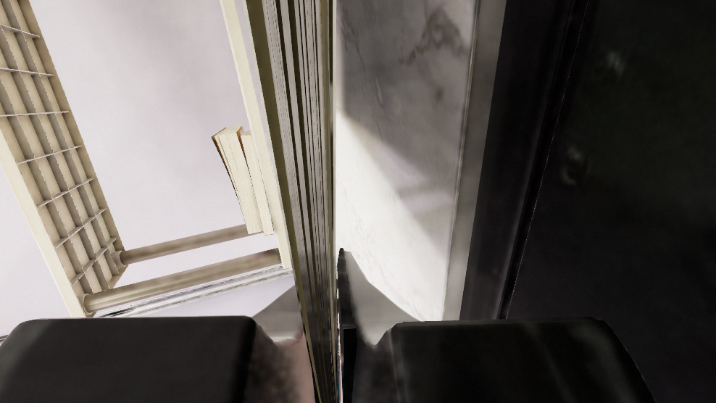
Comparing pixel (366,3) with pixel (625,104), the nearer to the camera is pixel (625,104).
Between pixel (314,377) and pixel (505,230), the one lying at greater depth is pixel (505,230).
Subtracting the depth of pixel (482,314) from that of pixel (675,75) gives -10 cm.
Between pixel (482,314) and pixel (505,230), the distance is 5 cm.
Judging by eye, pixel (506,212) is 13 cm from the camera.
